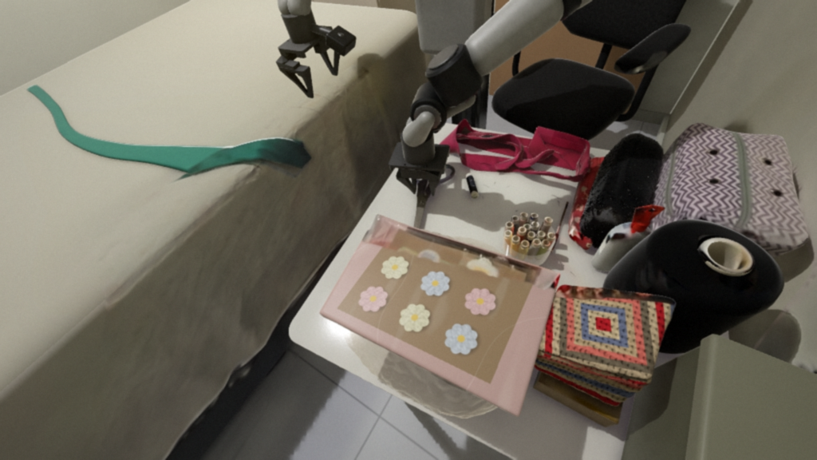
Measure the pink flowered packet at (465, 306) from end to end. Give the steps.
Physical span ≈ 25.3 cm
Edge pixels: (355, 250), (540, 345)
Span in pixels = √((540 − 355)² + (345 − 250)²) = 208 px
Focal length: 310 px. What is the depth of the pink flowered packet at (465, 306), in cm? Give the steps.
Distance from the camera = focal length × physical span / span in pixels = 310 × 25.3 / 208 = 37.7 cm
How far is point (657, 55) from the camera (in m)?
0.870
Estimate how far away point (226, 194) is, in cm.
73.6
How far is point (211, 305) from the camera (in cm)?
80.3
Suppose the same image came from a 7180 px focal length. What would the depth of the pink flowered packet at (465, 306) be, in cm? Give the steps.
Distance from the camera = focal length × physical span / span in pixels = 7180 × 25.3 / 208 = 873.3 cm
